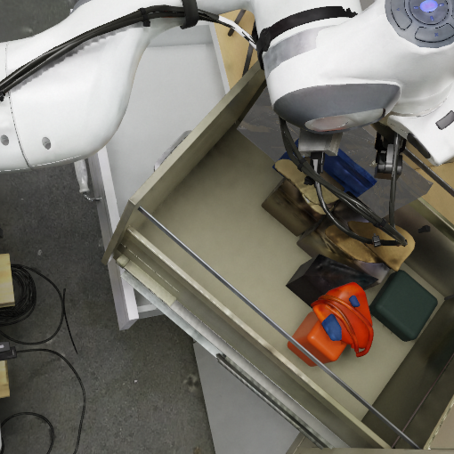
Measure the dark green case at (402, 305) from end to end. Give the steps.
Actual size ≈ 8.9 cm
Edge pixels: (381, 287), (425, 324)
Size in pixels = sqrt((425 - 381)^2 + (324 - 287)^2) = 57 px
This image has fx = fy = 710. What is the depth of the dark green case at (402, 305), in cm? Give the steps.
Depth = focal length * actual size / size in pixels = 710 * 8.9 / 57 = 110.9 cm
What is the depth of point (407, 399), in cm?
101.9
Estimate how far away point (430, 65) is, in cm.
57.3
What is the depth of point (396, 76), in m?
0.589
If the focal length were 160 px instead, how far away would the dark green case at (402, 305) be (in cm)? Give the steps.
Depth = focal length * actual size / size in pixels = 160 * 8.9 / 57 = 25.0 cm
